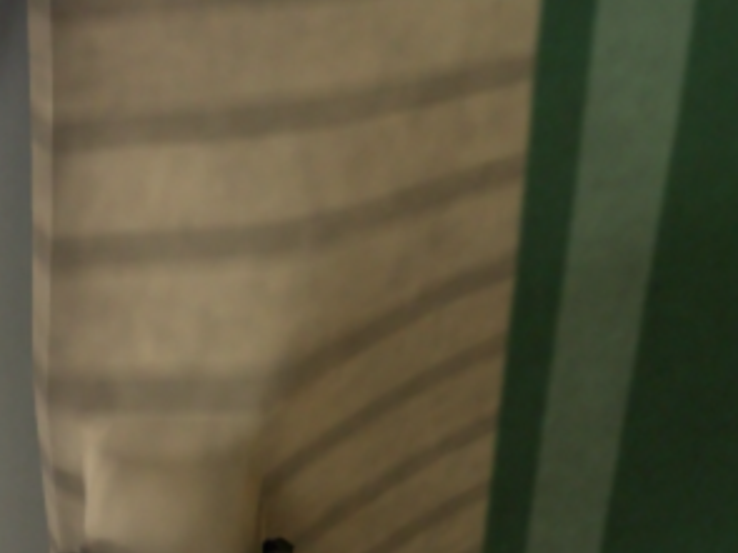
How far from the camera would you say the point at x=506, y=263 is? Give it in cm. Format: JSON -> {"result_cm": 10.4}
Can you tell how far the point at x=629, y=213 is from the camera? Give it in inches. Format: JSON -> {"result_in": 4.3}
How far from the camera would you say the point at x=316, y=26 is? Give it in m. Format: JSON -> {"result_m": 0.091}
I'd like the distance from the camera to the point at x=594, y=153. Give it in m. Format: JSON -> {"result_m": 0.104}
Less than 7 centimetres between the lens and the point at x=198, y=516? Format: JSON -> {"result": false}
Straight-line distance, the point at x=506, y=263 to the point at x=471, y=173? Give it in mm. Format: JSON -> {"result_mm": 8}
